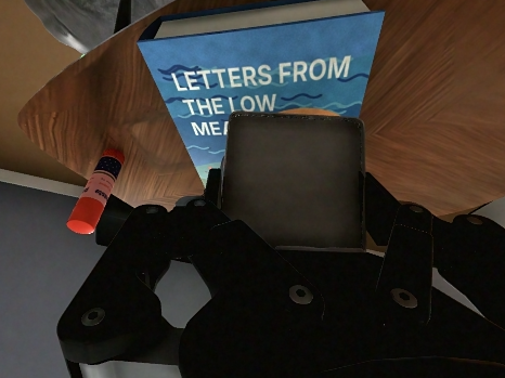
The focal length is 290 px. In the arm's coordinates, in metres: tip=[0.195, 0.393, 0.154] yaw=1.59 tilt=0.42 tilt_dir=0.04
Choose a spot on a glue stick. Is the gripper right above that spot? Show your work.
Glue stick: at (109, 169)
Spot straight below the gripper: (276, 97)
Gap right in the picture ≈ -0.177 m
Gap up in the picture ≈ -0.116 m
Picture right, in the arm's axes = (cos(yaw), sin(yaw)) = (cos(1.59), sin(1.59)) = (-0.019, 1.000)
Picture up, in the arm's axes = (-sin(yaw), cos(yaw)) = (-1.000, -0.019)
Move = gap right × picture right + gap up × picture up = -0.177 × (-0.019, 1.000) + (-0.116) × (-1.000, -0.019) = (0.119, -0.175) m
Goal = tip + move = (0.195, 0.393) + (0.119, -0.175) = (0.314, 0.218) m
Distance to move = √(0.119² + (-0.175)²) = 0.212 m
Lined up (within 0.02 m)? 0.212 ≥ 0.02, so no
